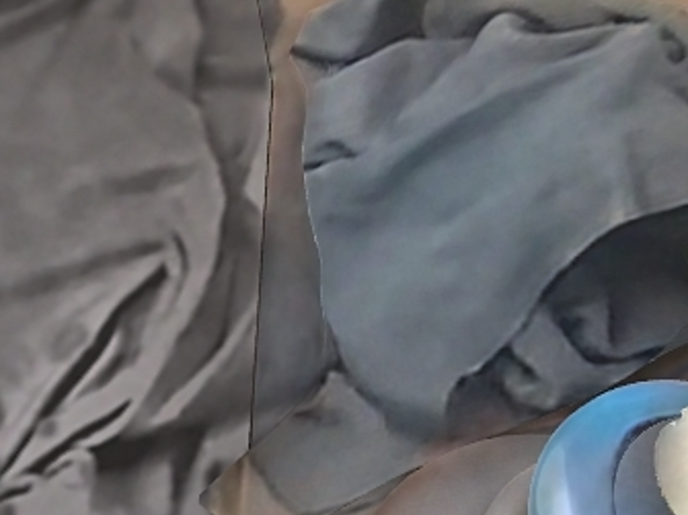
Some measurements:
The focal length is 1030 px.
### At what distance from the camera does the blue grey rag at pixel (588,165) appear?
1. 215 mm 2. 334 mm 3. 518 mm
2

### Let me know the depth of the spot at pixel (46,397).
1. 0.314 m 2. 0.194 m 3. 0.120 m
1

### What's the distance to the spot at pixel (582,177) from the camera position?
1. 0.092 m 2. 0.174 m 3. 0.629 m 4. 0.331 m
4

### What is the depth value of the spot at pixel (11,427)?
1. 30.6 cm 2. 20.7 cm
1

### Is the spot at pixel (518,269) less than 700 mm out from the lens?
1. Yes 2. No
1

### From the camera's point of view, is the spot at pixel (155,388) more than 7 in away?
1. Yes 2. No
1

